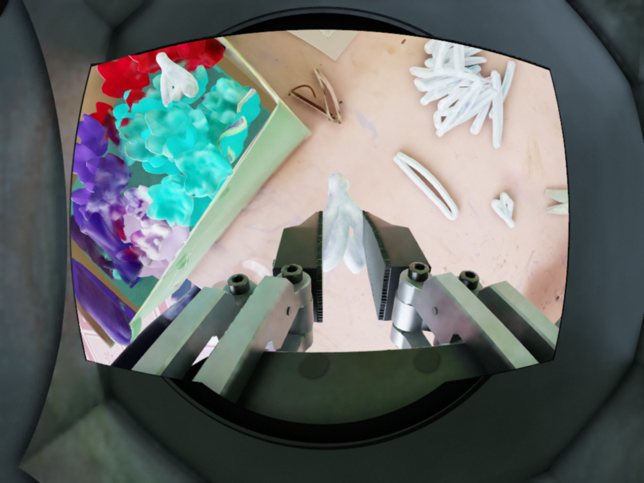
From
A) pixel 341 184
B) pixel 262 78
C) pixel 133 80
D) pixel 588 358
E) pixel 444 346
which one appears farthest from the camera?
pixel 133 80

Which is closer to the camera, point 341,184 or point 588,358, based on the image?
point 588,358

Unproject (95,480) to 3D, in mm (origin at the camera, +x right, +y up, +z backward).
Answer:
(-12, -12, -8)

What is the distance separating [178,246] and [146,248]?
29mm

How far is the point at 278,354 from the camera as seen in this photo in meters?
0.05

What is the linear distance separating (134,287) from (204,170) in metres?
0.15

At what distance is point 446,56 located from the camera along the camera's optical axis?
0.807 feet

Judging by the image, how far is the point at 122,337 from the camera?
0.623 feet

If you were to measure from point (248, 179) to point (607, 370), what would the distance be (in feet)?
0.71

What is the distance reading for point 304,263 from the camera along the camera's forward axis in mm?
81

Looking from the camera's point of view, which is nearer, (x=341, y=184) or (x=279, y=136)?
(x=341, y=184)

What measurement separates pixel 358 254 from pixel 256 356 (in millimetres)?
84

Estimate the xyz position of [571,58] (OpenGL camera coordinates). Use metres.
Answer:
(0.018, 0.013, -0.012)

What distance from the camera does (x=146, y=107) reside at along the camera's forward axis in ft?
0.56

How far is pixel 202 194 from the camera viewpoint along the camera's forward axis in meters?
0.17

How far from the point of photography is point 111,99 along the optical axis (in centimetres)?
20.3

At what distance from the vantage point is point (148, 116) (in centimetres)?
14.8

